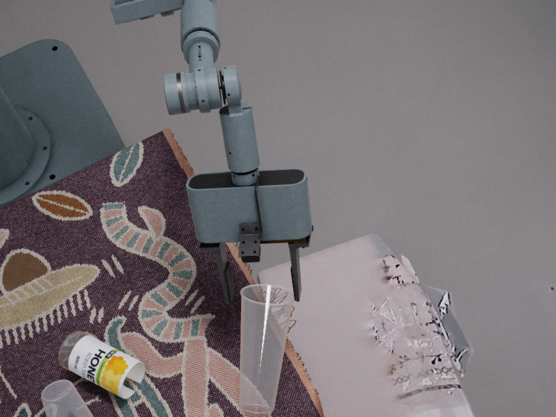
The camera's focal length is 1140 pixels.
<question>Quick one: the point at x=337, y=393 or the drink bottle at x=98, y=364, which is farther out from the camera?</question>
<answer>point at x=337, y=393</answer>
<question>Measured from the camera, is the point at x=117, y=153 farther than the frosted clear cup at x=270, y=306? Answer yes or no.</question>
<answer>yes</answer>
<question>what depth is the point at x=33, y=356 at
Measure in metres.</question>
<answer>1.70</answer>
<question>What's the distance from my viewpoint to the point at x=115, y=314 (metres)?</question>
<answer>1.72</answer>
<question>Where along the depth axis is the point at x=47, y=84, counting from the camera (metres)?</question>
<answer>2.41</answer>
